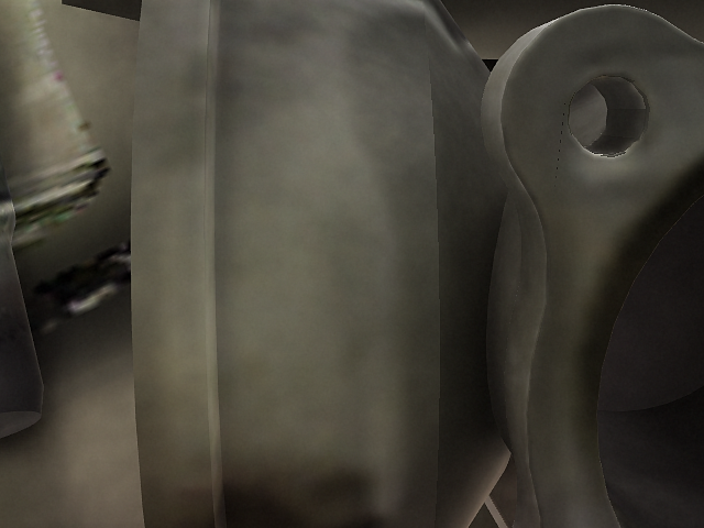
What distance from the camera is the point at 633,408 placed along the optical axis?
16.7cm

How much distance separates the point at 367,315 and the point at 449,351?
0.50 inches

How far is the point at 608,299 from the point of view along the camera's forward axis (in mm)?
83

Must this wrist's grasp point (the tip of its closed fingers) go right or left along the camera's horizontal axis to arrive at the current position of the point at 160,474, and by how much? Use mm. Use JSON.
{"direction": "left", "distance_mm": 24}

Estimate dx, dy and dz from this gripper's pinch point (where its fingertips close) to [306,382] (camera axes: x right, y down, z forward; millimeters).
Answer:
(-10, -5, 17)

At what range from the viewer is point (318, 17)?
0.104 metres

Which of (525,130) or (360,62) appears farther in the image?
(360,62)

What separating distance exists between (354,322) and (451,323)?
1.4 centimetres

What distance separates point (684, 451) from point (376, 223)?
0.080 meters

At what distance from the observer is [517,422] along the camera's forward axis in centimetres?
9.0

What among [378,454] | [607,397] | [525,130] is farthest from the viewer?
[607,397]

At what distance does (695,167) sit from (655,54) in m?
0.011

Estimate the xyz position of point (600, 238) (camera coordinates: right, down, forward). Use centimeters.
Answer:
(2.3, -0.2, 8.2)

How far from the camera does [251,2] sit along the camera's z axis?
0.333ft

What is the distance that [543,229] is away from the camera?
82 mm

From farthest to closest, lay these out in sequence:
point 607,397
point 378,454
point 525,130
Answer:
1. point 607,397
2. point 378,454
3. point 525,130

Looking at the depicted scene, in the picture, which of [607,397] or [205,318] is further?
[607,397]

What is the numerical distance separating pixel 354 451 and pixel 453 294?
0.072 feet

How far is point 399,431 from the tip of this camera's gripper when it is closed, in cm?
2.4

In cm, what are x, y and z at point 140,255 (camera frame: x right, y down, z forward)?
(-2.0, -0.1, 8.4)

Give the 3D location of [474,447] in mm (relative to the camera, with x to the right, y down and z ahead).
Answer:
(16, 24, 115)

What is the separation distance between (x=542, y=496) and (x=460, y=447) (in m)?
0.026

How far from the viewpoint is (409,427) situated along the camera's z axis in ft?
0.337

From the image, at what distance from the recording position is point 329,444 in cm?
9.8

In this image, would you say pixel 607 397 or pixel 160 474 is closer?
pixel 160 474

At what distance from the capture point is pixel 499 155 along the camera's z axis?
0.279ft
